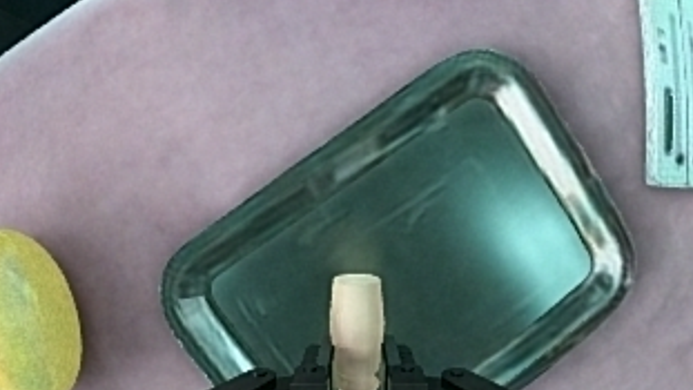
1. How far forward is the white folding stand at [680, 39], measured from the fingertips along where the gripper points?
Something like 0.058 meters.
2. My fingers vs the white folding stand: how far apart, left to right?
It comes to 0.227 meters right.
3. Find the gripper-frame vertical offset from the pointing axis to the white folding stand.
0.178 meters up relative to the gripper axis.
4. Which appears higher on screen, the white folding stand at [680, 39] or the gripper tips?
In the photo, the white folding stand at [680, 39] appears higher than the gripper tips.
